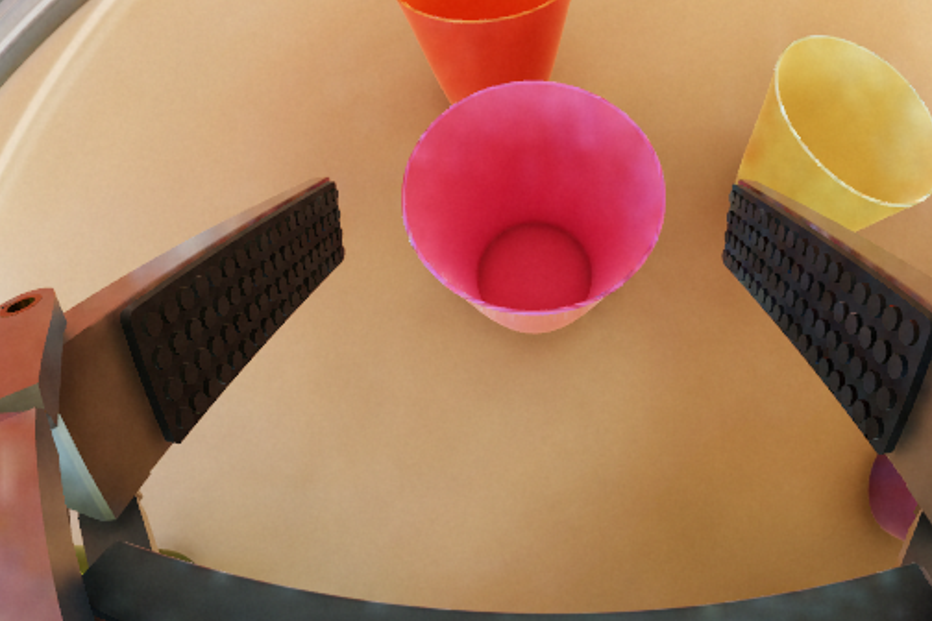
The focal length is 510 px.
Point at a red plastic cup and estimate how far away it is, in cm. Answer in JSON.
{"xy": [470, 10], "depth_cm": 23.4}
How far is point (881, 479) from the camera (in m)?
0.180
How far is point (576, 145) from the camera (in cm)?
17.8
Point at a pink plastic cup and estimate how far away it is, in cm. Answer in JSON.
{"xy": [555, 217], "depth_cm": 22.4}
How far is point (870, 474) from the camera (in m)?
0.194
